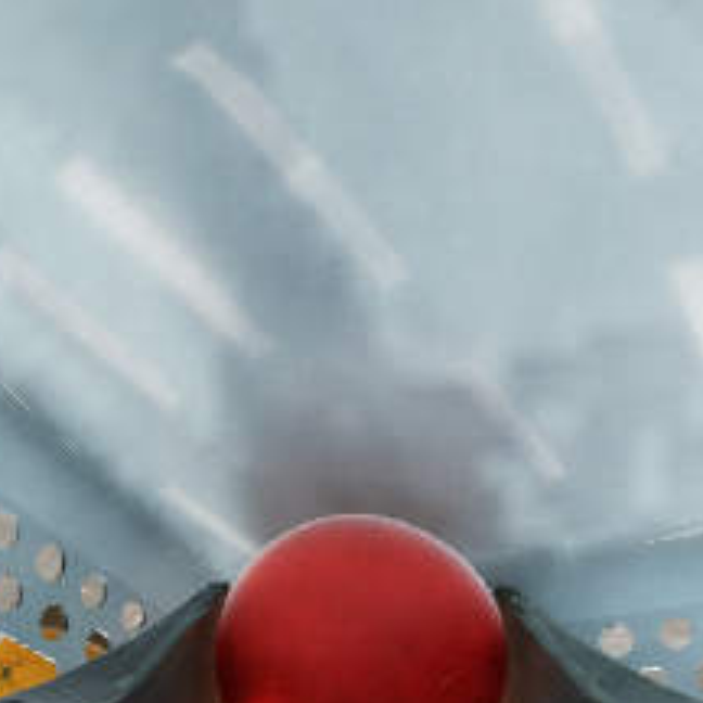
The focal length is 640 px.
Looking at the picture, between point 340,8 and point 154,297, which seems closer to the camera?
point 340,8

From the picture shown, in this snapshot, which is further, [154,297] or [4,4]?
[154,297]

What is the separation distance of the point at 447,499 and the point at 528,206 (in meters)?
0.070

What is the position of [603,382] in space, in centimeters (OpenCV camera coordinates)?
(4.3, 0.4, 10.3)

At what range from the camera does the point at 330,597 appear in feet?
0.330

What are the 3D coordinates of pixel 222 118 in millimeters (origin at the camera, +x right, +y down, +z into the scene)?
(-16, -31, 79)

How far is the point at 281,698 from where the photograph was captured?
0.095 m

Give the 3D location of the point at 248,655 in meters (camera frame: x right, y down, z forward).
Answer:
(-0.019, 0.053, 0.102)

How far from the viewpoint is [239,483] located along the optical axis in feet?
0.441

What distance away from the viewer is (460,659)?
101 millimetres

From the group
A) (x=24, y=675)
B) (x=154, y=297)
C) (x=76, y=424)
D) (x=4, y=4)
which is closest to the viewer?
(x=4, y=4)

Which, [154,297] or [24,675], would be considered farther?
[24,675]

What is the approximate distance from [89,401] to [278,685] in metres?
0.066

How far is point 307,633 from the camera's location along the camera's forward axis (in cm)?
9.7

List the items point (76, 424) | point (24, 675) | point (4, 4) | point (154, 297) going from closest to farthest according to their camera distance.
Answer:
point (4, 4)
point (154, 297)
point (76, 424)
point (24, 675)

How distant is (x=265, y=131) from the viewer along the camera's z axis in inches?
3.15

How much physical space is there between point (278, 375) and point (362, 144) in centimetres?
4.6

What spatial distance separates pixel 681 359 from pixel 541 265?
3.1 cm

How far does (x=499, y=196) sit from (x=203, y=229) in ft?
0.136

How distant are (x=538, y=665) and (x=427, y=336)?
5.8 cm

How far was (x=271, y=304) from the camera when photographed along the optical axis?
10.0cm

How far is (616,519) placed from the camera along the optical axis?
0.130 m

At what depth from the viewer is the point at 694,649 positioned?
0.386 feet
